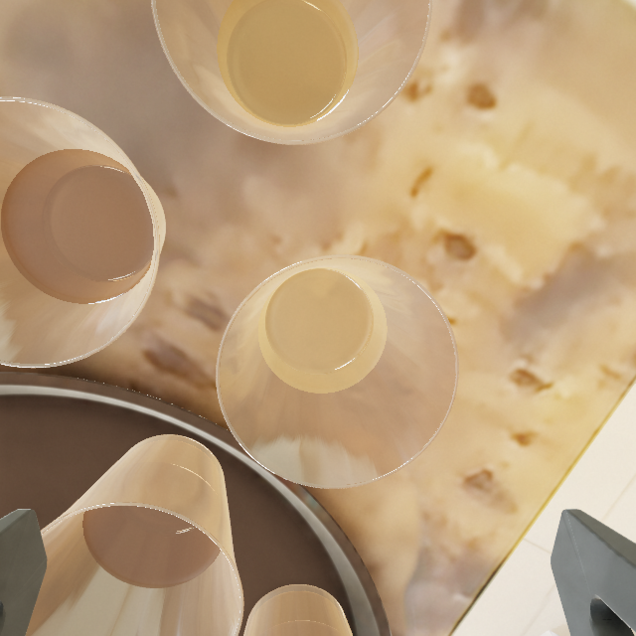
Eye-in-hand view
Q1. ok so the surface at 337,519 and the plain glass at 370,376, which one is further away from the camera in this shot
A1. the surface at 337,519

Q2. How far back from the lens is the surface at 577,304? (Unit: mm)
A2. 271 mm

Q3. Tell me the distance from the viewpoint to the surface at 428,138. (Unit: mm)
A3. 249 mm

